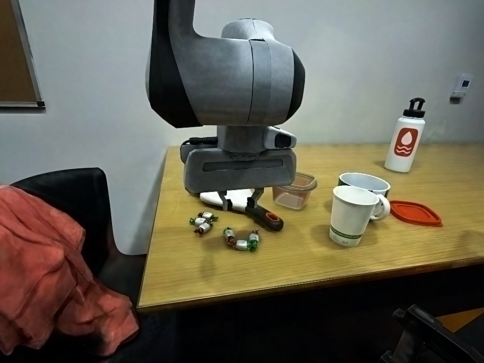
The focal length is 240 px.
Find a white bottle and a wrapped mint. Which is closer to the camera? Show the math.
White bottle: at (406, 149), depth ≈ 93.5 cm
Wrapped mint: at (246, 246), depth ≈ 48.0 cm
Comparison: 48.0 < 93.5
Closer to the camera: wrapped mint
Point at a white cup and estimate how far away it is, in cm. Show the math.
Location: (348, 218)
Edges: (333, 241), (359, 187)
Apparent span = √((359 - 333)² + (241 - 187)²) = 60 px
Real span ≈ 13.0 cm
Depth = focal length · real span / apparent span = 240 · 13.0 / 60 = 52.0 cm
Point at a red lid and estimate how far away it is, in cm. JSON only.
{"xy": [419, 215], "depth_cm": 64.1}
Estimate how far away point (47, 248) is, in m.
0.45
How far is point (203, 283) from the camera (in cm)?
40.3
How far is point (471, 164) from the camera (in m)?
1.13
